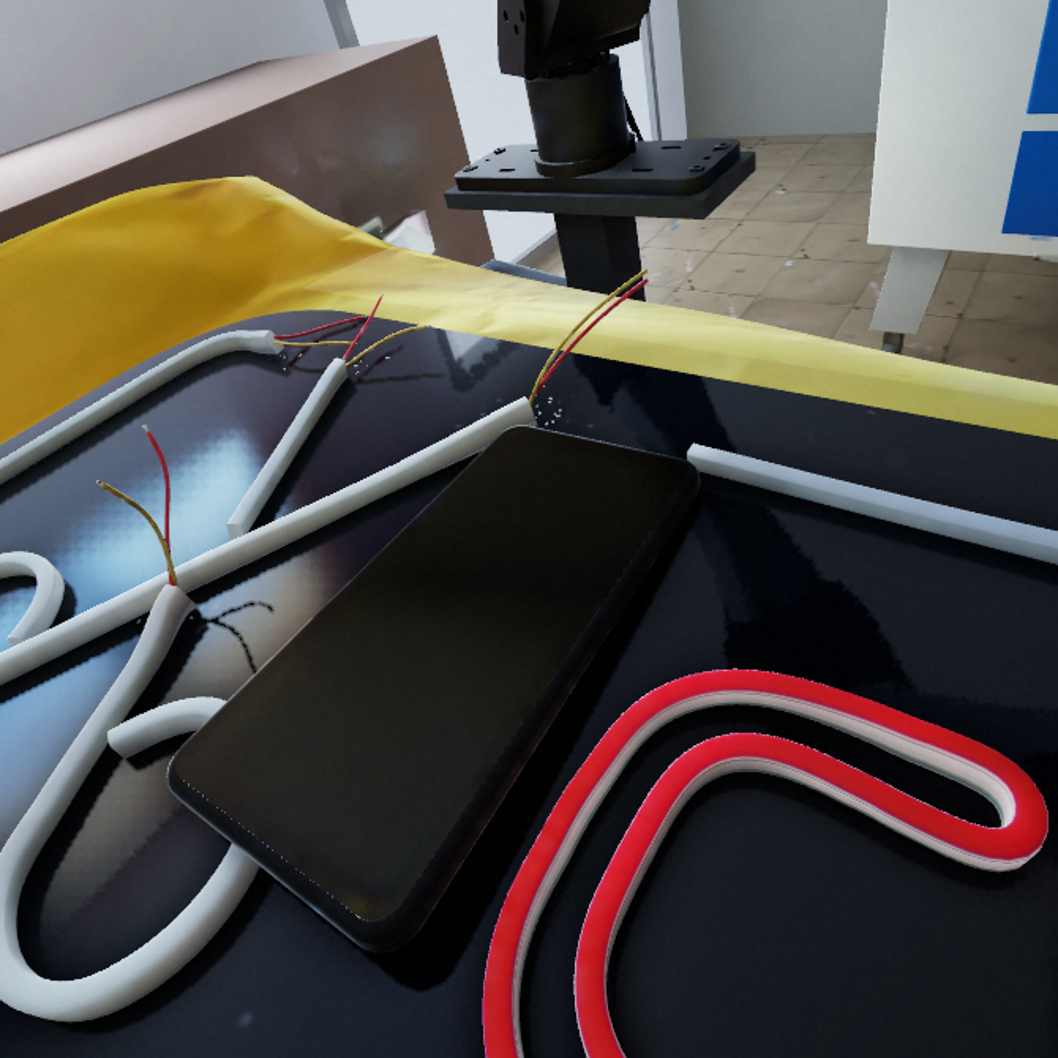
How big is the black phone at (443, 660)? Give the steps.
Real size ≈ 15.6 cm
Endpoints: (270, 874), (618, 445)
Size in pixels = √((618 - 270)² + (874 - 445)²) = 552 px
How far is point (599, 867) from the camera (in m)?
0.150
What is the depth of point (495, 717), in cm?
16.6
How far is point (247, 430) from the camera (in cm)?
32.7
